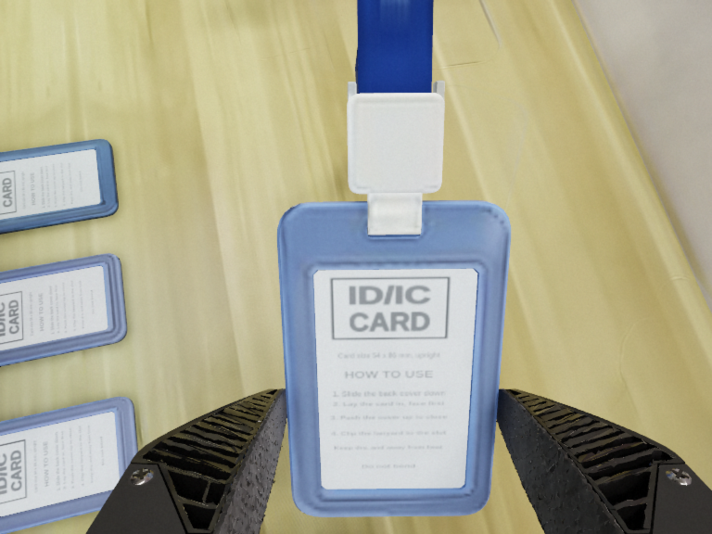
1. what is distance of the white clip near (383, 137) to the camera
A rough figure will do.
5 in
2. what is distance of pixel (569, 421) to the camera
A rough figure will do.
5 in
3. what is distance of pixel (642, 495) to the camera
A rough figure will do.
4 in
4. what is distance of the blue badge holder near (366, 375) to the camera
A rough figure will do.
6 in
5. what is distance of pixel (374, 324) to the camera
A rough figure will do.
6 in
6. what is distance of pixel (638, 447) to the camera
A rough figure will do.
5 in
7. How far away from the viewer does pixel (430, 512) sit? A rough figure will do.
6 in
